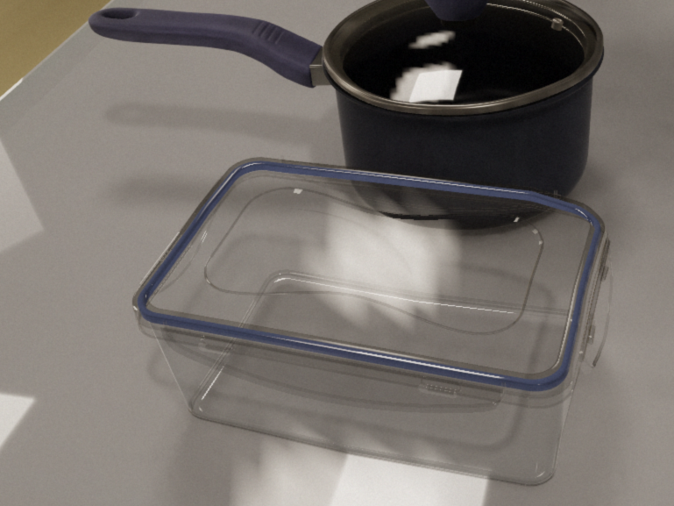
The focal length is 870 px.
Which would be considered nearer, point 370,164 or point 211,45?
point 370,164

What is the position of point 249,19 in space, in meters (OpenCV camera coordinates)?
(-0.056, -0.150, 0.567)

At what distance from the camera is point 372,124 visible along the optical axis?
1.627ft

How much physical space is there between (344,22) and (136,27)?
135mm

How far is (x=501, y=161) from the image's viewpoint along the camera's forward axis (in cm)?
48.4

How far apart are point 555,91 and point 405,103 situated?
8.0cm

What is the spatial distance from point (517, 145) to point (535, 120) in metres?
0.02

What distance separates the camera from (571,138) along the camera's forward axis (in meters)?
0.50

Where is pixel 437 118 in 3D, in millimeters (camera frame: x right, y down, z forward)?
(53, -71, 463)

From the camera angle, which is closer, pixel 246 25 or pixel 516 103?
pixel 516 103

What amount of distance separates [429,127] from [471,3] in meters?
0.08

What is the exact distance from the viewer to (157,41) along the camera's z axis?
0.57 meters

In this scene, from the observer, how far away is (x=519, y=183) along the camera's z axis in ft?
1.63

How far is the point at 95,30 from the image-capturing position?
584 mm

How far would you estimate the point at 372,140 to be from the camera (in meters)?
0.50

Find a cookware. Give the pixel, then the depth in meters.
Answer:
(454, 18), 0.501 meters

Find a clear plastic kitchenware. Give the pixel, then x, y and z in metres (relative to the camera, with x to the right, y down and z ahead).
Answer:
(360, 251), at (0.011, -0.001, 0.401)

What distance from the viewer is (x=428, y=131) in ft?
1.56

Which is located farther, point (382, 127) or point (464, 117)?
point (382, 127)
